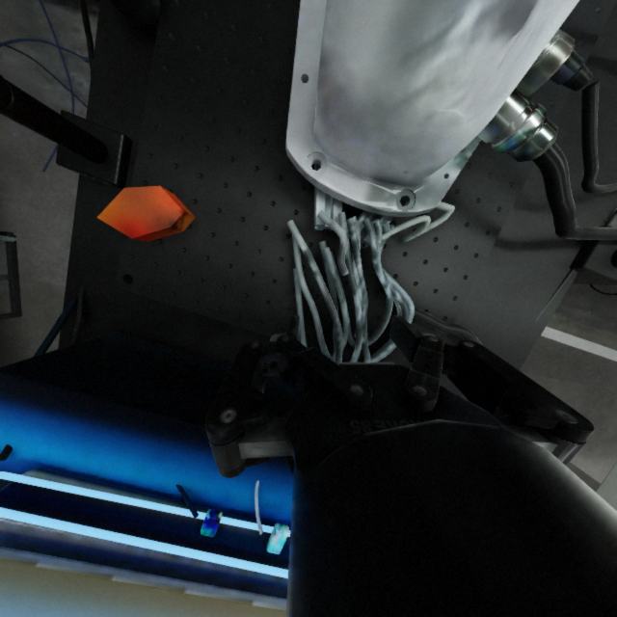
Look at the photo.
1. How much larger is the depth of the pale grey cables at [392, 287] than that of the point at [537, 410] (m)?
approximately 0.120 metres
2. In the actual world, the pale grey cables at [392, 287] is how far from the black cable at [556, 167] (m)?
approximately 0.134 metres
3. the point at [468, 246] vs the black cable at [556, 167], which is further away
the point at [468, 246]
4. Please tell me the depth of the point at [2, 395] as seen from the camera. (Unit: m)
approximately 0.145 metres
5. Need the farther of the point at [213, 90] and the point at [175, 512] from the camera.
the point at [213, 90]
